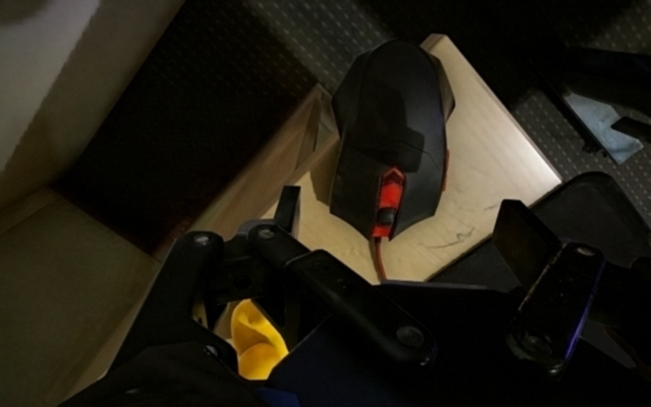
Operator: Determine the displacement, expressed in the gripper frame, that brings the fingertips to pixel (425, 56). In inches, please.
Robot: right 1, up 2 and forward 2
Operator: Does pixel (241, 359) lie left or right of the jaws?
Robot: left
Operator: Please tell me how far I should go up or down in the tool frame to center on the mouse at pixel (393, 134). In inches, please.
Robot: up 1
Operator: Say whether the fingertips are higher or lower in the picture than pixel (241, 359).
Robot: higher
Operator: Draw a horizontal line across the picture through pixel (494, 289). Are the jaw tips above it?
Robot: yes
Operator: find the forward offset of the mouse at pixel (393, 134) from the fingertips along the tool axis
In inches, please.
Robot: 1
